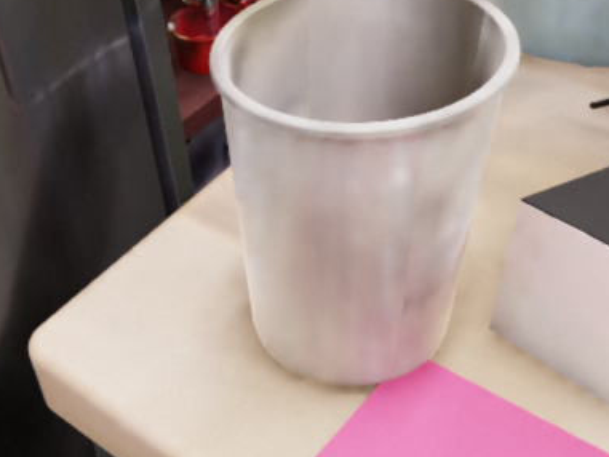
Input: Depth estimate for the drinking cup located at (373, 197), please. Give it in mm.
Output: Approx. 289 millimetres.
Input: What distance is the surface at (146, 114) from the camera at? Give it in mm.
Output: Approx. 790 millimetres.
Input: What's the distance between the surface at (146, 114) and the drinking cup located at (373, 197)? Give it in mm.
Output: Approx. 530 millimetres.
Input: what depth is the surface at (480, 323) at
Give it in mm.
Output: Approx. 376 millimetres.
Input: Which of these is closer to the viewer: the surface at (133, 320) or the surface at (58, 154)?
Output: The surface at (133, 320).
